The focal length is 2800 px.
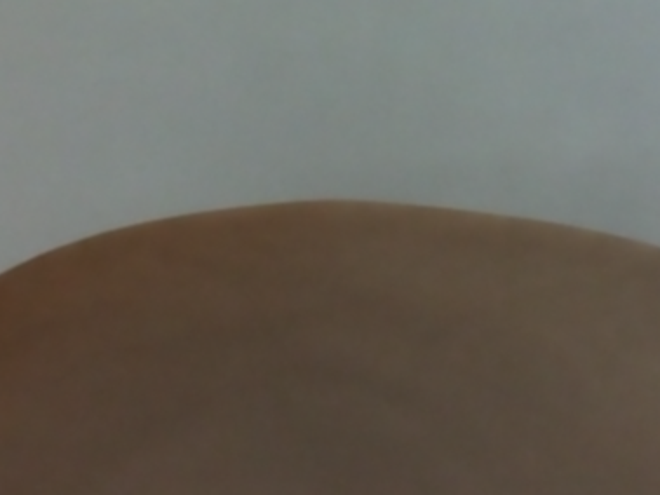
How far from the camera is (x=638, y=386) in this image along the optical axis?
1.215 ft

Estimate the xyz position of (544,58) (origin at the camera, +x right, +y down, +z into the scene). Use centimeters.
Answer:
(3.8, -3.3, 49.3)

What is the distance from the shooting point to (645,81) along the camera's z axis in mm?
492

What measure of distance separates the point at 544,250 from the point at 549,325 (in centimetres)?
1.5

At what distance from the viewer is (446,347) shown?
1.212 ft

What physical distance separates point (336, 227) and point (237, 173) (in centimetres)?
13.2

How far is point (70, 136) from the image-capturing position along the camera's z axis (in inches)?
20.32

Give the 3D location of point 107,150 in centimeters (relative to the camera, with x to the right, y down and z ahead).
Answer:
(-4.1, -1.8, 51.6)

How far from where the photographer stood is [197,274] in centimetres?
38.1

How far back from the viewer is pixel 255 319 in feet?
1.227

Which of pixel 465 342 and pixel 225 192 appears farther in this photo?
pixel 225 192

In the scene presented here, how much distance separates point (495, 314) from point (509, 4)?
12.9cm

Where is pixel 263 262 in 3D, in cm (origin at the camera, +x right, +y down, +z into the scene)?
(-0.9, 0.2, 37.9)

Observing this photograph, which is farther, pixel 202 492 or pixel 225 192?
pixel 225 192

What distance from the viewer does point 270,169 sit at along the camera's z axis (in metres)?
0.511

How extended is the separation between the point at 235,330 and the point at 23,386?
0.031 metres

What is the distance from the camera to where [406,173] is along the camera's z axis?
507mm

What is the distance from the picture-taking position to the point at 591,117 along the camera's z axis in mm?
496

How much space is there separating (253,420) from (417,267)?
3.0cm

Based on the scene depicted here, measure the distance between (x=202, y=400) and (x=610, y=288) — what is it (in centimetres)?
5.7
